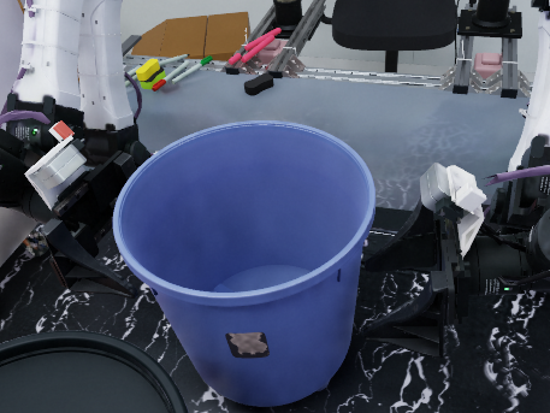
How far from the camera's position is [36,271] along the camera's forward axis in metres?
0.840

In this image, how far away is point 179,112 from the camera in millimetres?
1140

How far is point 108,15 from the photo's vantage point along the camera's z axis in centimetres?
75.3

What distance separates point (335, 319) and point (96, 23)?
51.8cm

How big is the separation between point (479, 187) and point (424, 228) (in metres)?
0.385

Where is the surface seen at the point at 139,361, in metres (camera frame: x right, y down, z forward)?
(-0.098, 0.114, 0.391)

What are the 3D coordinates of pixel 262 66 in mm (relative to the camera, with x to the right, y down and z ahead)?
(-26, -333, 1293)

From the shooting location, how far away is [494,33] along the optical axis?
1.208 meters

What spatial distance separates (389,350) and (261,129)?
32.3 centimetres

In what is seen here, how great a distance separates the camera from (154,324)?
0.741 m

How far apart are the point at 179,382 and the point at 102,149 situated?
1.174 feet

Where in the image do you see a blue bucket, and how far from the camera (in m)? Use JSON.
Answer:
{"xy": [270, 200], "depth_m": 0.664}

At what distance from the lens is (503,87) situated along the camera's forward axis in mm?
1058

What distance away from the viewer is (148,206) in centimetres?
57.2

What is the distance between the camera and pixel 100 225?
0.679m
